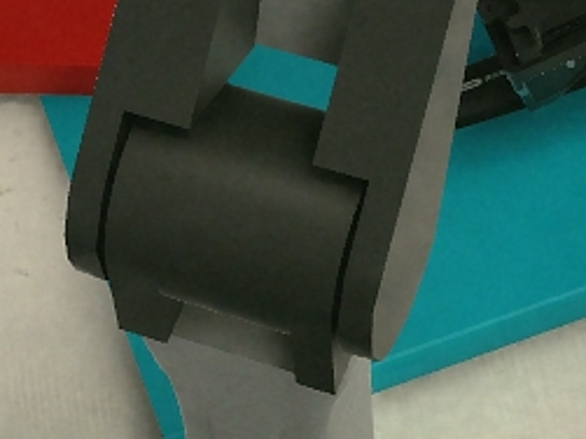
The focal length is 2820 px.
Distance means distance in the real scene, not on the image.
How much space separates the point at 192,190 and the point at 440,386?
41.9 centimetres

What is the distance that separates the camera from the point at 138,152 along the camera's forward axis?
29.82 inches

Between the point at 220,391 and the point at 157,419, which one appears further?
the point at 157,419

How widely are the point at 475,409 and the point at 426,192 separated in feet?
1.288

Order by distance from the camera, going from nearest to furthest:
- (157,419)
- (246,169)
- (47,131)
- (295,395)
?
(246,169), (295,395), (157,419), (47,131)

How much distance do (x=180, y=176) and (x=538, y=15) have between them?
353mm

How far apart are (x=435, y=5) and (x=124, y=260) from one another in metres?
0.112

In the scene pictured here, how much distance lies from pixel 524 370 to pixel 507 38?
145mm

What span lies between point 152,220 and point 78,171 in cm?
2.5

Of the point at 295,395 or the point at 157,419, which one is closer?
the point at 295,395

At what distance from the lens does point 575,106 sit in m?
1.190

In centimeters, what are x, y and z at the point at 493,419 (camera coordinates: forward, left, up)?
(114.8, -8.1, -8.1)

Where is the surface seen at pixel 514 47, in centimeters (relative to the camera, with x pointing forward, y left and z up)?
(108.2, -8.5, 6.6)

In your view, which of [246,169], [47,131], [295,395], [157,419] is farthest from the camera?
[47,131]

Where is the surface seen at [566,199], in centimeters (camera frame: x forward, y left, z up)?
(116.7, -11.3, 0.8)

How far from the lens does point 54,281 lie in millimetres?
1191

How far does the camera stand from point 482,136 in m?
1.187

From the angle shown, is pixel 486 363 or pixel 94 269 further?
pixel 486 363

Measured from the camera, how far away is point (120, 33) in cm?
75.4

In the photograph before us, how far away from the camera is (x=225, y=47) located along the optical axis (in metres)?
0.763

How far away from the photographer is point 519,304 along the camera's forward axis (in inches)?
45.07

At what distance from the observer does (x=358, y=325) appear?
2.463 ft

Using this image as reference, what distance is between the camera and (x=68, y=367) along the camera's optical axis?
1.173m
